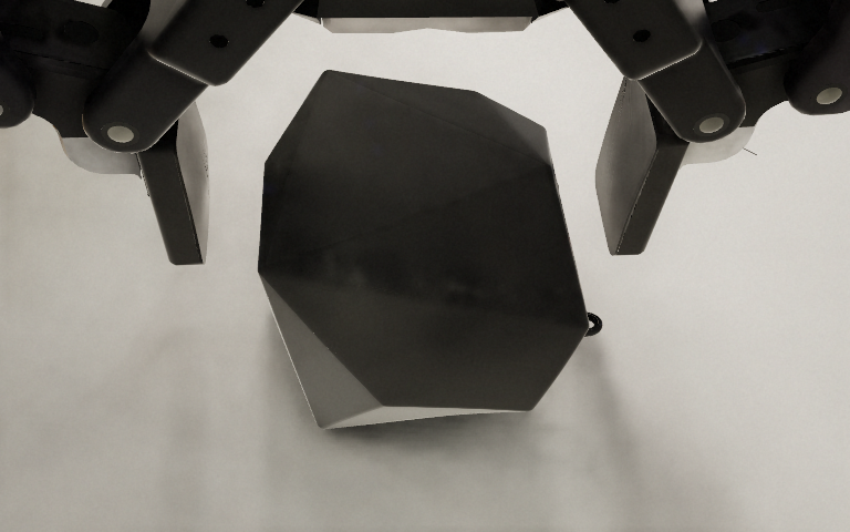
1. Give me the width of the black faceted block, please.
55 millimeters
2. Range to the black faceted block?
173 millimeters
